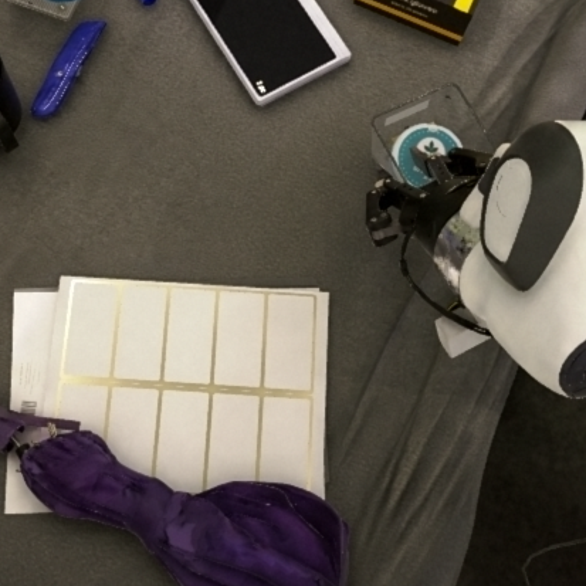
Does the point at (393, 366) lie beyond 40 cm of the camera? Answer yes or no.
yes

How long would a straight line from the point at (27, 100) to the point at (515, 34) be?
55.9 cm

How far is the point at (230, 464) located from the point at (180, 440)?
5.4 cm

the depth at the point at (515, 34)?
98.5 cm

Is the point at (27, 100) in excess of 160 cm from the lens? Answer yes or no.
no

